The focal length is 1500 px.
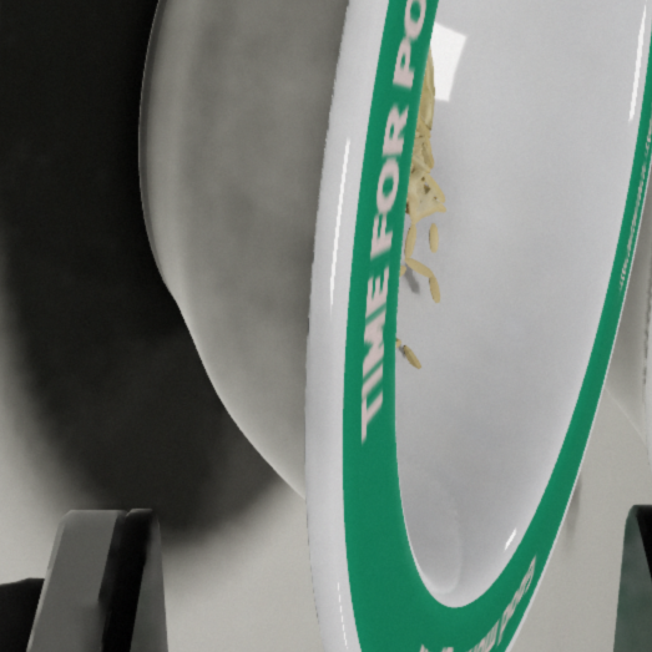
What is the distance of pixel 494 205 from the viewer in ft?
0.859

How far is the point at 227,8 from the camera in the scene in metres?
0.165

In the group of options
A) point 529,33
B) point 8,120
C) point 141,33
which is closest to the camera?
point 8,120

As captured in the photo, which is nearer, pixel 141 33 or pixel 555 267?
pixel 141 33

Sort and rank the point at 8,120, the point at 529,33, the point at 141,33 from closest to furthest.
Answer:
the point at 8,120
the point at 141,33
the point at 529,33

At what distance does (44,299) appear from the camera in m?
0.178

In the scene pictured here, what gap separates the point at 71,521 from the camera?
105 mm

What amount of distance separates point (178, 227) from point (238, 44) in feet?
0.084

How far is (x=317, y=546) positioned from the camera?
14.3cm

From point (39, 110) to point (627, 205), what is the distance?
13.0 centimetres

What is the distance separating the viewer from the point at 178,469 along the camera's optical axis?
223mm

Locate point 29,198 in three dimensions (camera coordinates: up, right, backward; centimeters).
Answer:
(1.4, -3.4, -17.0)

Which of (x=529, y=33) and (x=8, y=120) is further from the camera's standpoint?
(x=529, y=33)

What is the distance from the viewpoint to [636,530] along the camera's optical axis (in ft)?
0.344

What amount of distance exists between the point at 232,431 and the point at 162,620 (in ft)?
0.419

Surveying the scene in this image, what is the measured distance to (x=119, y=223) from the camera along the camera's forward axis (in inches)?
7.53

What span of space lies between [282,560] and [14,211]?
0.398 ft

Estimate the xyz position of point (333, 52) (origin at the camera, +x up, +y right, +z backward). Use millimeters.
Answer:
(28, 1, -151)

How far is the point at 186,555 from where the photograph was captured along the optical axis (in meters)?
0.232

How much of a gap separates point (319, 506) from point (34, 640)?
0.049 metres

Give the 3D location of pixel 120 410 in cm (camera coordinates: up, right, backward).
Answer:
(-1.1, -2.7, -20.2)

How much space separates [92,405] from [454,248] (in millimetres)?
86
